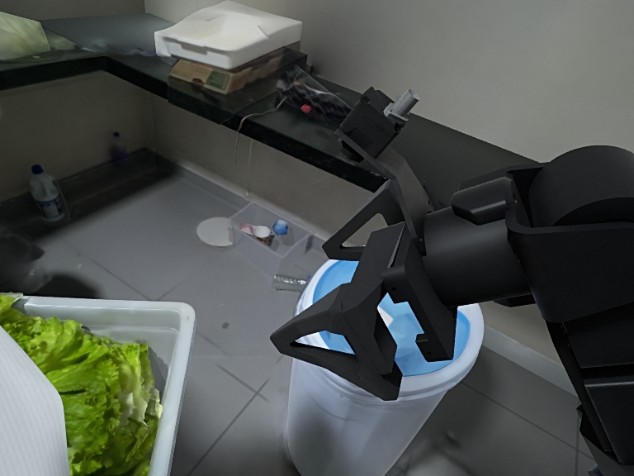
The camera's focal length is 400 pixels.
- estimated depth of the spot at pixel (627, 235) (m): 0.159
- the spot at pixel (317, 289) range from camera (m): 1.033
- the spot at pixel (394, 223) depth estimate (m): 0.296
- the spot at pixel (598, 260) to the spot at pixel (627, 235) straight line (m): 0.015
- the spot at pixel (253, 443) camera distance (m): 1.443
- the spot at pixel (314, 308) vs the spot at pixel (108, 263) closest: spot at pixel (314, 308)
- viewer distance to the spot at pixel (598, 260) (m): 0.168
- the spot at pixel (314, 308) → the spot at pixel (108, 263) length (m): 2.049
